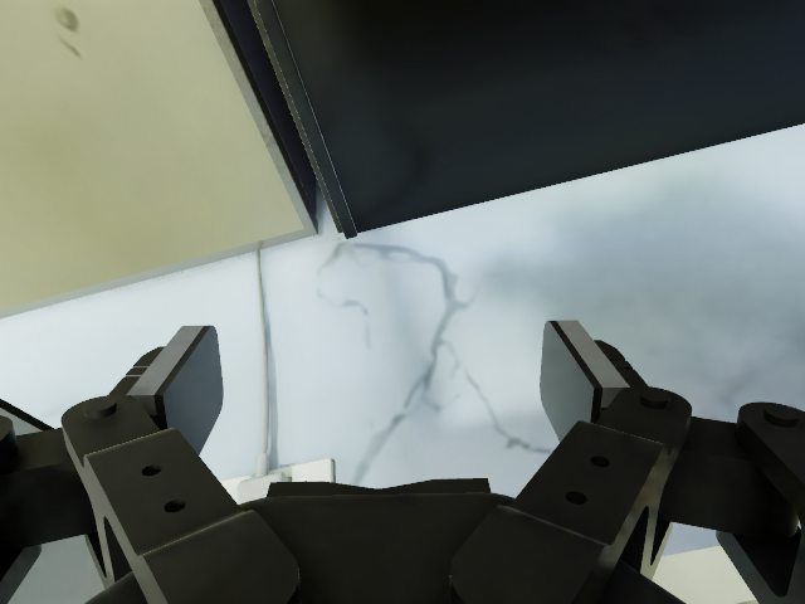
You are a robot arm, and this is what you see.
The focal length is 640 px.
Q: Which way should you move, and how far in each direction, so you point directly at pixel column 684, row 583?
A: Right 11.4 centimetres; down 12.0 centimetres.
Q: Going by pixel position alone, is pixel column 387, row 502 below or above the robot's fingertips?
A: Below.
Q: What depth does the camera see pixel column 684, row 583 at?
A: Roughly 24.7 centimetres.
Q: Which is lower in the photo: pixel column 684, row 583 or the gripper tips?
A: Pixel column 684, row 583.
